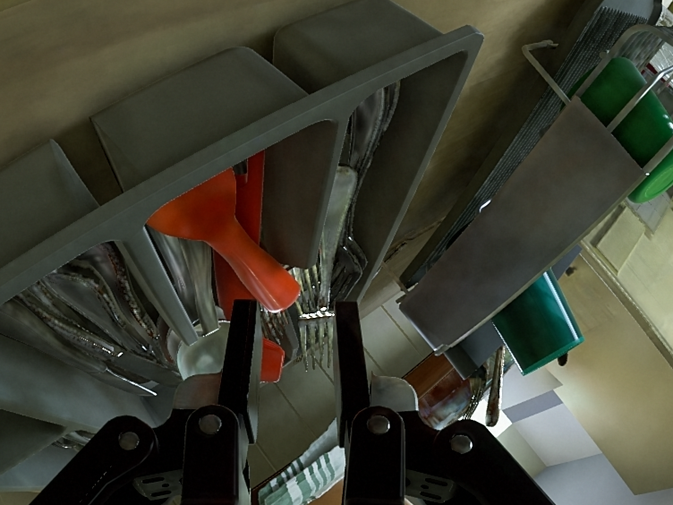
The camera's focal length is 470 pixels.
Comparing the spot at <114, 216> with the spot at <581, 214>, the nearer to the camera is the spot at <114, 216>.
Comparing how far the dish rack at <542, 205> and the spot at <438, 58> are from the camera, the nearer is the spot at <438, 58>.
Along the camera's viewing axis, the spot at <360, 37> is 5 inches out.
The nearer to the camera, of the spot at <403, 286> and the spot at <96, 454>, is the spot at <96, 454>.
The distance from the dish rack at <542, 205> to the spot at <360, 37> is 9 inches.
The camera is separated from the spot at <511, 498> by 3 inches.
